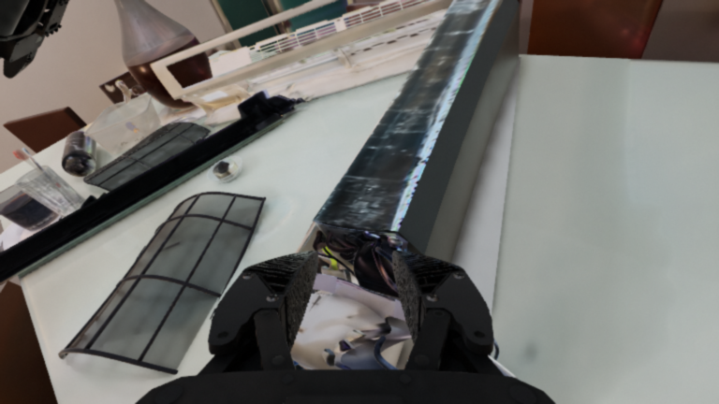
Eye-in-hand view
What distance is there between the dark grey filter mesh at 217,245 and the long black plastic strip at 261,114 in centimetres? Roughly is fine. 43
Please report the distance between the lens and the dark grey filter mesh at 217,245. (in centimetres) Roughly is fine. 51
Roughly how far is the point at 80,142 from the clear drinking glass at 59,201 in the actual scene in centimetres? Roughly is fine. 35
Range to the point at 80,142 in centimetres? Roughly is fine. 93
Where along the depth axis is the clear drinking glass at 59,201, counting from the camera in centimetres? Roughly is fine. 68
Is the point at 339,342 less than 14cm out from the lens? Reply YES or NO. NO
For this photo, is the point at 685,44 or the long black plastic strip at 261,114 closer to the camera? long black plastic strip at 261,114
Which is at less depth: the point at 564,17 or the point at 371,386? point at 371,386
